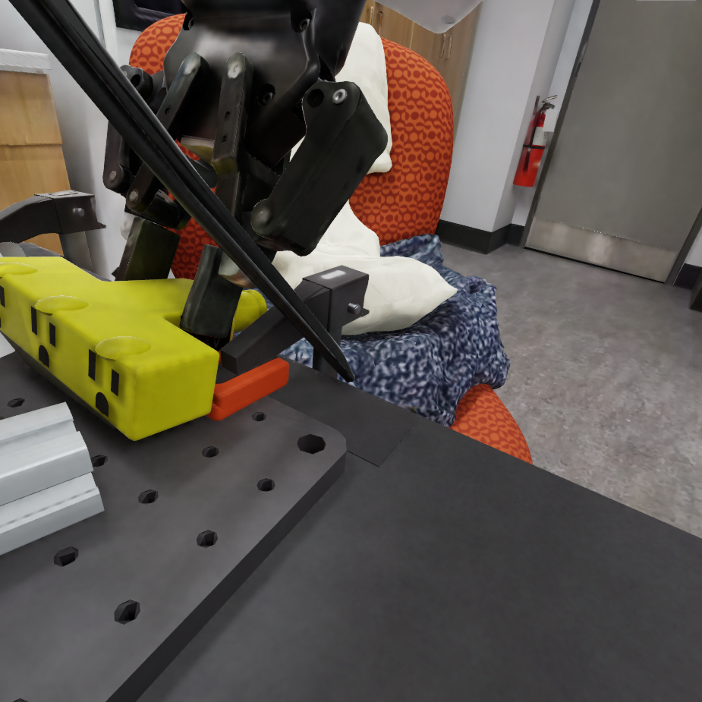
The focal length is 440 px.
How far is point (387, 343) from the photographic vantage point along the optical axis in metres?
0.563

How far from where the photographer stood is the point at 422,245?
0.753 metres

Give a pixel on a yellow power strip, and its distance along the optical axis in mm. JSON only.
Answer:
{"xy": [129, 347], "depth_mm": 137}

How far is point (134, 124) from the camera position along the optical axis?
11.2 cm

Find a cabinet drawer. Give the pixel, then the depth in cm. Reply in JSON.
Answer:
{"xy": [4, 119], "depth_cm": 100.3}

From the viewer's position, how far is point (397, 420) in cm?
19.9

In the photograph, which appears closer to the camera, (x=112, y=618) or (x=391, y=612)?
(x=112, y=618)

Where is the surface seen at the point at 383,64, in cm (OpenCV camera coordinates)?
(4.9, -43.0, 67.7)

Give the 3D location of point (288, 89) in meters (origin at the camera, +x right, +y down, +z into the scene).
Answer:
(-0.023, -0.096, 0.165)

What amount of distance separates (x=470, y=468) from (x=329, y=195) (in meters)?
0.119

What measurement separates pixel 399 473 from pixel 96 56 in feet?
0.504

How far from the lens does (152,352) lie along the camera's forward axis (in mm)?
141

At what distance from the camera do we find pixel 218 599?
11.7 cm

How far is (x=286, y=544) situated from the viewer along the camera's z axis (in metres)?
0.139

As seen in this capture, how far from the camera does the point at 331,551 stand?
13.9cm

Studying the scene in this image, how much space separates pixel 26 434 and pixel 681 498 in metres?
1.539

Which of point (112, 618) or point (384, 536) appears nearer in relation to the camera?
point (112, 618)

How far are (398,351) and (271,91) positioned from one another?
1.315ft

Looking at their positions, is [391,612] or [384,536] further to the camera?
[384,536]
